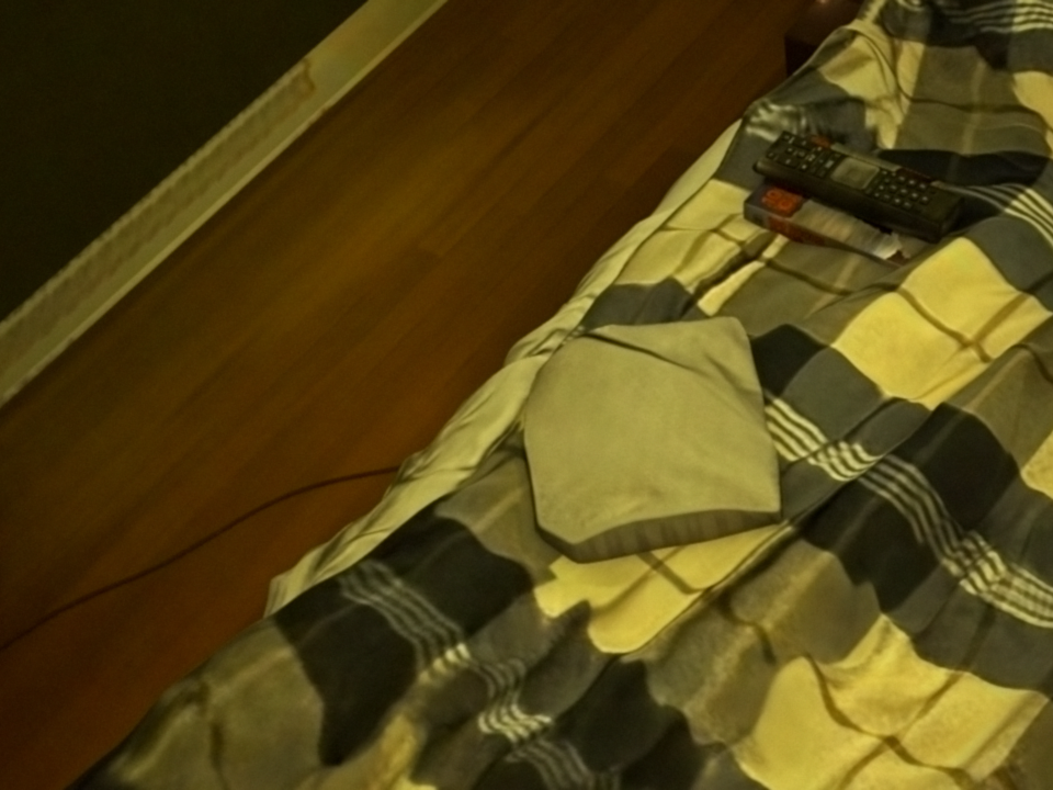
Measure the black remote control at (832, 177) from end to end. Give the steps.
True span ≈ 18.1 cm
Edges: (764, 152), (956, 223)
Apparent span = √((956 - 764)² + (223 - 152)²) = 205 px
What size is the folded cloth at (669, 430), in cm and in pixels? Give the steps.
True span ≈ 18.8 cm
Edges: (526, 458), (765, 413)
Apparent span = √((765 - 526)² + (458 - 413)²) = 243 px
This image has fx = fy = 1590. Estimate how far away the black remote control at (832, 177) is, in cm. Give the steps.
Distance from the camera = focal length × true span / apparent span = 1590 × 18.1 / 205 = 140.4 cm
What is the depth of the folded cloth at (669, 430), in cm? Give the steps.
Distance from the camera = focal length × true span / apparent span = 1590 × 18.8 / 243 = 123.0 cm
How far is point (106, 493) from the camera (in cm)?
222.4
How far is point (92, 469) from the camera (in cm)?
225.8
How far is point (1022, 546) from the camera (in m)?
1.156
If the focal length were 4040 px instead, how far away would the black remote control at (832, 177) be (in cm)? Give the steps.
Distance from the camera = focal length × true span / apparent span = 4040 × 18.1 / 205 = 356.7 cm
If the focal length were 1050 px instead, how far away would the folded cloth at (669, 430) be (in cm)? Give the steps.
Distance from the camera = focal length × true span / apparent span = 1050 × 18.8 / 243 = 81.2 cm
